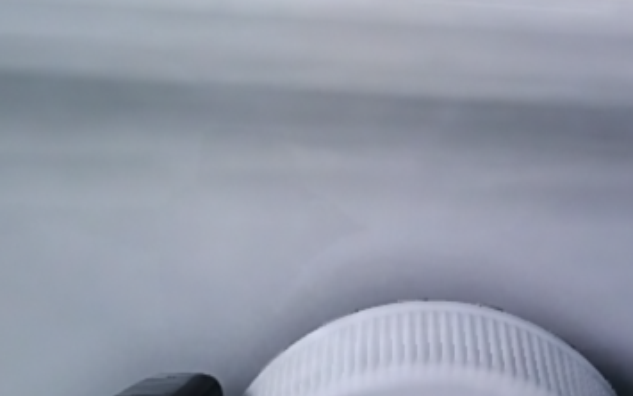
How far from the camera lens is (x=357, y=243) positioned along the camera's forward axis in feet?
0.312

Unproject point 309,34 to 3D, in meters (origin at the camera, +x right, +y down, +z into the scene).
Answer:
(-0.001, -0.013, 0.081)

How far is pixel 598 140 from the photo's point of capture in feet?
0.284

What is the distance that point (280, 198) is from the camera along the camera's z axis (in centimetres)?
9.4

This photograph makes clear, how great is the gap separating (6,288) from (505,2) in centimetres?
5.5

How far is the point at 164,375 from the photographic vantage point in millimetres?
91

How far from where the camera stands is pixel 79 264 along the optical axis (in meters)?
0.098

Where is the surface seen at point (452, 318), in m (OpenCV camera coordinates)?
(0.012, 0.010, 0.085)

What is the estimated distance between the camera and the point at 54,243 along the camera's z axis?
9.8 cm

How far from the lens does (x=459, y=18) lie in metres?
0.079

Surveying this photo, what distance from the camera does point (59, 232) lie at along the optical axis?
97mm

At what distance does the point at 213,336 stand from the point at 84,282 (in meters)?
0.013

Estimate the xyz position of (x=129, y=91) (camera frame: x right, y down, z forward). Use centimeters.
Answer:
(-1.6, -0.9, 8.6)

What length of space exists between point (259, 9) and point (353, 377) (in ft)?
0.099

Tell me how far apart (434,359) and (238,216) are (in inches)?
1.04

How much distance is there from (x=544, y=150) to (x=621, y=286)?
0.017 metres

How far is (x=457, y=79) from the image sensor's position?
81mm

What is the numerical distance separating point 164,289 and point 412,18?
3.7cm
